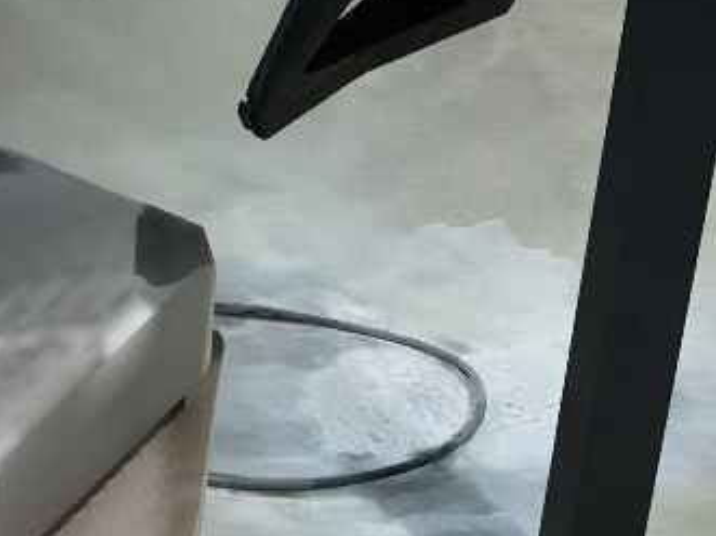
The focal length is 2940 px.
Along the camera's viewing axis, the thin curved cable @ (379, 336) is 2.38 meters out.
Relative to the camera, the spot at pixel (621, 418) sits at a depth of 1.95 meters.
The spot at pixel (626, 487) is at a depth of 1.99 meters.
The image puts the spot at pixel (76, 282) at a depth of 0.67 meters.
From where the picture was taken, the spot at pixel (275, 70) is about 0.65 meters away.
